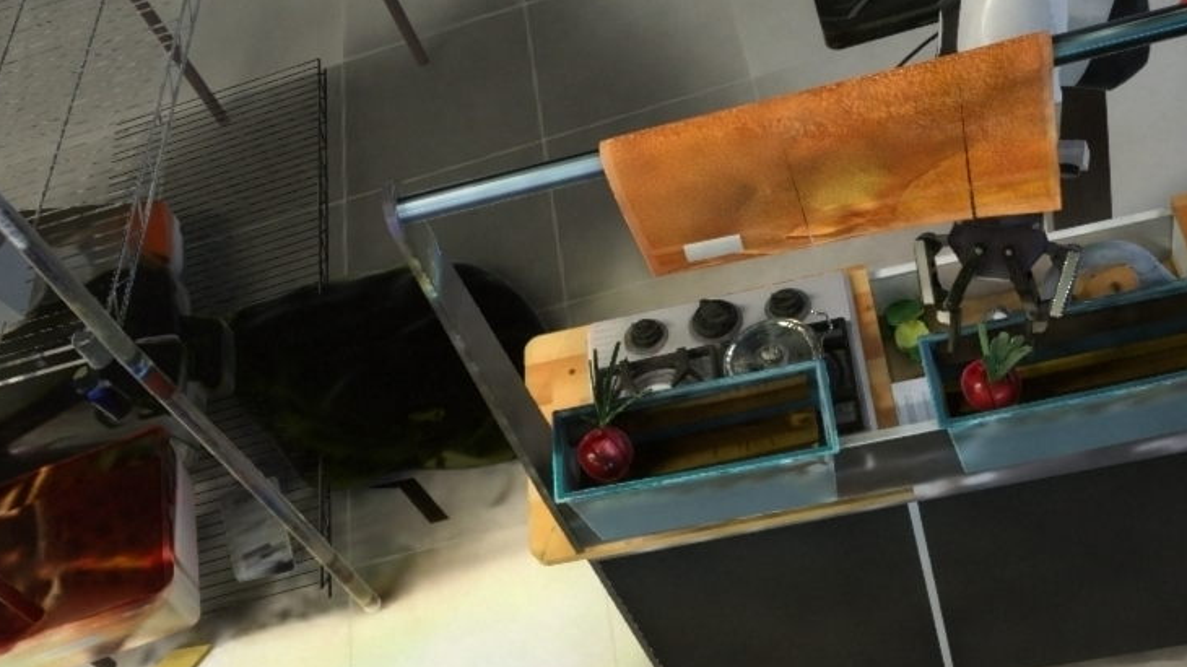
Prompt: Guess how far the red vegetable at column 612, row 448 is from the lens. Use m. Number only.
Response: 1.35

Prompt: Guess how far the grey faucet at column 1155, row 270 is from the lens. Use m. Number only.
Response: 1.28

Prompt: Guess how far the red radish at column 989, row 387 is from the lens. Use m. Number only.
Response: 1.27

Prompt: Guess how far the orange towel is from the lens. Use m. Number only.
Response: 1.11

Prompt: The orange towel length (m)? Number only.
Response: 0.33

